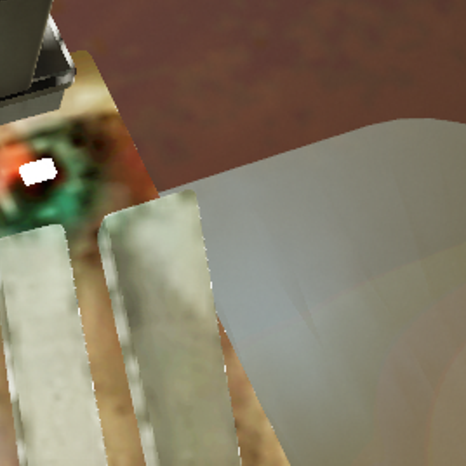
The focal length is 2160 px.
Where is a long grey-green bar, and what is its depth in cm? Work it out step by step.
Location: (169, 322)
Endpoints: (120, 343), (219, 326)
Apparent size = √((219 - 120)² + (343 - 326)²) = 100 px
Real size ≈ 4.0 cm
Depth = focal length × real size / apparent size = 2160 × 4.0 / 100 = 86.4 cm
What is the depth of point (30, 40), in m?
0.645
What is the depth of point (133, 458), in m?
0.848
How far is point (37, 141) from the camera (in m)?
0.920
